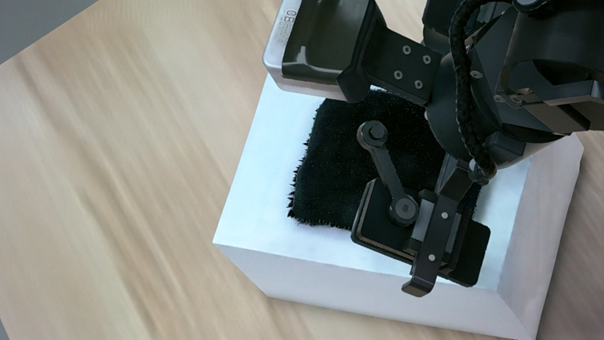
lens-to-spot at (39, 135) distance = 1036 mm
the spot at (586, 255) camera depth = 884 mm
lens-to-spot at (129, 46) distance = 1043 mm
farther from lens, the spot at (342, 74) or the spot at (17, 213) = the spot at (17, 213)
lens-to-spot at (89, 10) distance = 1065 mm
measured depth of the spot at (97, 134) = 1022 mm
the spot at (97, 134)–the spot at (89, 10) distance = 90 mm
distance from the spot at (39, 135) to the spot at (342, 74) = 365 mm
